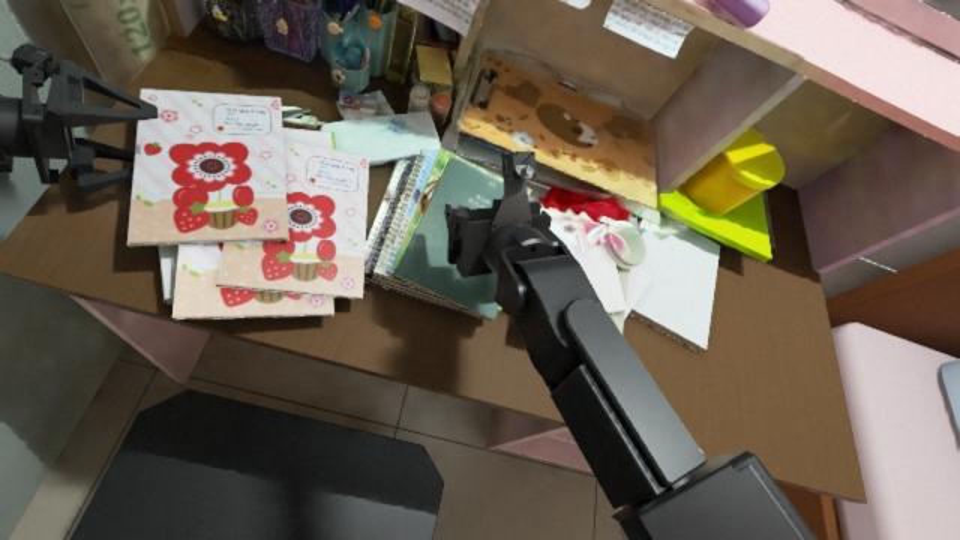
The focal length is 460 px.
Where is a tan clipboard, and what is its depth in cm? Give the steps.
Pixel: (585, 150)
Opposite edges: (472, 91), (655, 167)
Apparent size = √((655 - 472)² + (167 - 91)²) = 198 px
Actual size ≈ 33.5 cm
Distance from the camera = focal length × actual size / apparent size = 460 × 33.5 / 198 = 77.8 cm
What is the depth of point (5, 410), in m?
0.790
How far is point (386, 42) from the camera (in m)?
0.716
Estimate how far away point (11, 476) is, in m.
0.859
